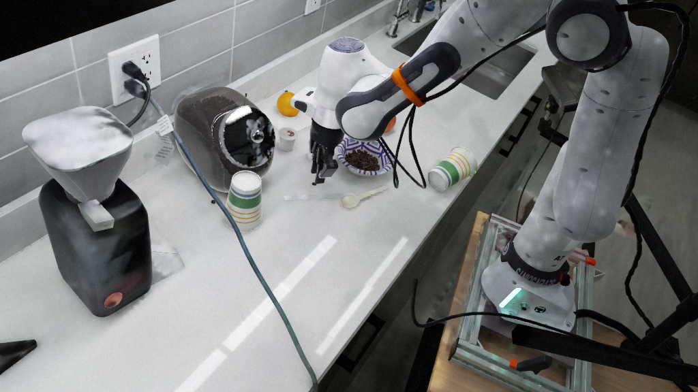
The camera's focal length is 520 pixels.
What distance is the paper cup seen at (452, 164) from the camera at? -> Approximately 131.7 centimeters.
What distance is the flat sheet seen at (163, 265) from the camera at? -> Approximately 101.3 centimeters.
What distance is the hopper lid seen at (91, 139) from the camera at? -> Approximately 72.8 centimeters.
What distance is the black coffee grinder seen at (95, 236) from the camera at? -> Approximately 77.9 centimeters.
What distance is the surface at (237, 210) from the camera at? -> Approximately 107.5 centimeters.
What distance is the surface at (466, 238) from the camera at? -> Approximately 247.9 centimeters.
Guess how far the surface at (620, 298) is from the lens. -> About 241.7 centimeters from the camera.
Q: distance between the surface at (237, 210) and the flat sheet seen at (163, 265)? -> Roughly 17.7 centimeters.
